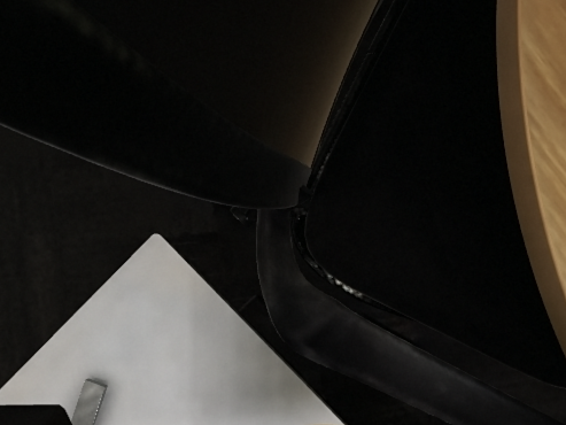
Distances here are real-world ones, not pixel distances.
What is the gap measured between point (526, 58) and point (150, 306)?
224 millimetres

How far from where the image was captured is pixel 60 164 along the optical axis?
3.350 ft

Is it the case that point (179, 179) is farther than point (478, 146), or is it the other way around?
point (478, 146)

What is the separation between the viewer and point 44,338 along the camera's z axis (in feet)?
3.26

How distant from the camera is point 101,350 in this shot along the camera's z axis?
220 mm

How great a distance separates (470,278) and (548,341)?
0.332 feet

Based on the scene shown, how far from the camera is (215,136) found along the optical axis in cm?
19.6

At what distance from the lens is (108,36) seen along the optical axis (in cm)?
13.8

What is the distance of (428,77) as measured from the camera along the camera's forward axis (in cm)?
52.8

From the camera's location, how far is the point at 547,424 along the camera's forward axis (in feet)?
1.12

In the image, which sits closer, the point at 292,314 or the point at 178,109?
the point at 178,109

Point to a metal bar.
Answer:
(90, 399)

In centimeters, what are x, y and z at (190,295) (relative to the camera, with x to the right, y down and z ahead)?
(-4.3, 3.8, 22.0)

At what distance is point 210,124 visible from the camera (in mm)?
191

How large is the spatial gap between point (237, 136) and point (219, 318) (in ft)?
0.27

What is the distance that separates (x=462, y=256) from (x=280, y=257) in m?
0.24

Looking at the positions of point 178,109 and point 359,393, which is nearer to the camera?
point 178,109

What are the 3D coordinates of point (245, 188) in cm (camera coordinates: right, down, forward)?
(-1.8, -1.1, 23.1)
